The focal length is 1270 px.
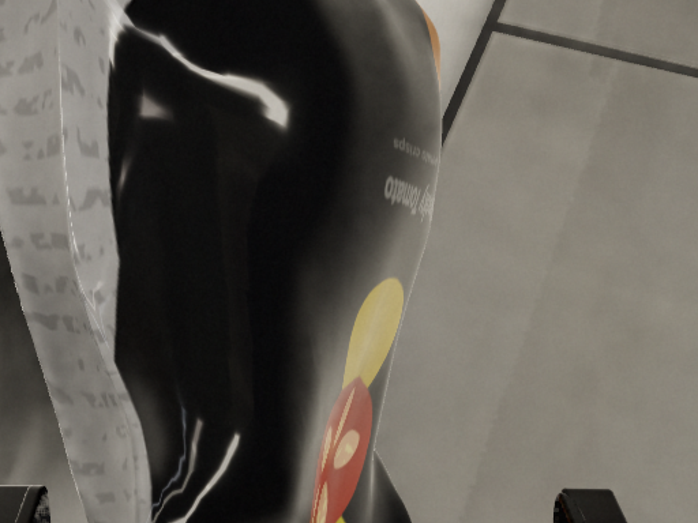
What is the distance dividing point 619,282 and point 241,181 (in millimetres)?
260

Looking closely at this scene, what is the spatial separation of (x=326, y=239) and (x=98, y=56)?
1.46 inches

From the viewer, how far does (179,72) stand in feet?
0.491

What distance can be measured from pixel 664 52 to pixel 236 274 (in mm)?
333

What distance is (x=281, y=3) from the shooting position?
15.4 centimetres

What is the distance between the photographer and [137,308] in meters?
0.141

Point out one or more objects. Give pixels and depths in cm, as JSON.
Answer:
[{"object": "black chip bag", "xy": [265, 198], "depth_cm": 15.4}]

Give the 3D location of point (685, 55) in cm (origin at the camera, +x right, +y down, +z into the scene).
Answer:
(11.6, -7.1, 44.8)

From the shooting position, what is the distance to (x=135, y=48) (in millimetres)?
148

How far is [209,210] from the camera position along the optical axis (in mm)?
148

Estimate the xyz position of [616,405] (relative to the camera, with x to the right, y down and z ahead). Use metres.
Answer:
(0.077, 0.041, 0.368)

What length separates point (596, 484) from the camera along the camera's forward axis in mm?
353

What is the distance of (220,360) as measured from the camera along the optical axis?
14.2 cm

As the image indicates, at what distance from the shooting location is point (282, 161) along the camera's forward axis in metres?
0.156
